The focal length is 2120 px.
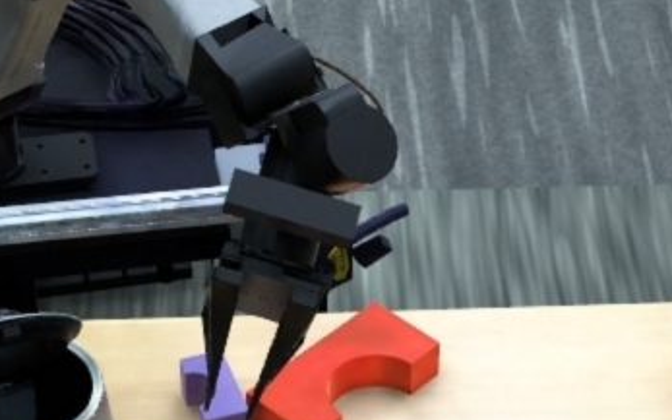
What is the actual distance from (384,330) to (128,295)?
1.567 metres

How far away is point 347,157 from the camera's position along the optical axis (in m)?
1.458

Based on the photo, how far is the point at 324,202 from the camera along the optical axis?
1.437 metres

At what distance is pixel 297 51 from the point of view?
5.017 feet

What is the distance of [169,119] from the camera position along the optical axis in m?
2.047

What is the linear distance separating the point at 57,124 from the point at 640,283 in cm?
145.0

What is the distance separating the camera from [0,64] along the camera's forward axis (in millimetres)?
1816

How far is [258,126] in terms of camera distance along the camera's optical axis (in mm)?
1529

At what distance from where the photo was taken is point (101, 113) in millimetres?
2036

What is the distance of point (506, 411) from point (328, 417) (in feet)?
0.508

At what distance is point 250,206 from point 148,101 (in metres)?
0.623

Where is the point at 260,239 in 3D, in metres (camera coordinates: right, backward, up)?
(-0.053, -1.499, -0.021)

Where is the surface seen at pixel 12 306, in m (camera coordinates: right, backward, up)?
(-0.323, -2.117, -0.097)

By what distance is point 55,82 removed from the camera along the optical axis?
212.4 cm

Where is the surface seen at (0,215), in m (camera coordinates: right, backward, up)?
(-0.304, -1.919, -0.005)

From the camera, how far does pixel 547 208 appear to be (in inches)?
134.61
